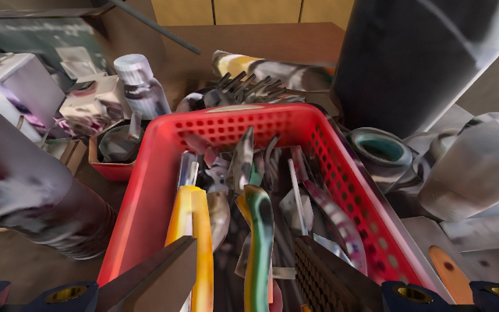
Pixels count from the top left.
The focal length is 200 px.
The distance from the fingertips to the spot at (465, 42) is 0.287 meters.
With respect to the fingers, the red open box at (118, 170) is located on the left.
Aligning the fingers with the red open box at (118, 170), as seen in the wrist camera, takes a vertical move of 0.052 meters up.
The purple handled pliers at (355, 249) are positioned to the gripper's right.
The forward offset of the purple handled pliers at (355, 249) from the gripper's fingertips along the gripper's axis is 0.069 meters.
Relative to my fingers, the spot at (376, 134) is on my right.
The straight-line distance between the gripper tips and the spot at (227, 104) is 0.285 meters.
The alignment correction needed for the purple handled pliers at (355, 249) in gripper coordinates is 0.090 meters right and 0.018 meters down.
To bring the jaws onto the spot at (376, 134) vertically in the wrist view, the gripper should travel 0.099 meters up.
